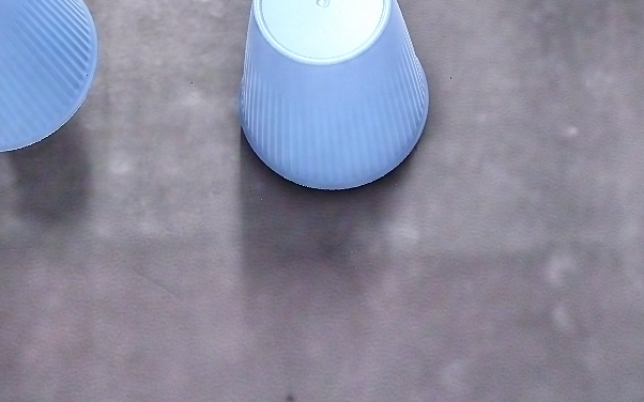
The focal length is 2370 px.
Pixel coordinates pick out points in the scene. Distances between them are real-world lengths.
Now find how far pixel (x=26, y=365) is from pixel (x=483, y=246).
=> About 20.1 centimetres apart.
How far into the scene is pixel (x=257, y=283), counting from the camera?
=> The depth is 101.6 centimetres.
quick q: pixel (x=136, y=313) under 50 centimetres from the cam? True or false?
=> false
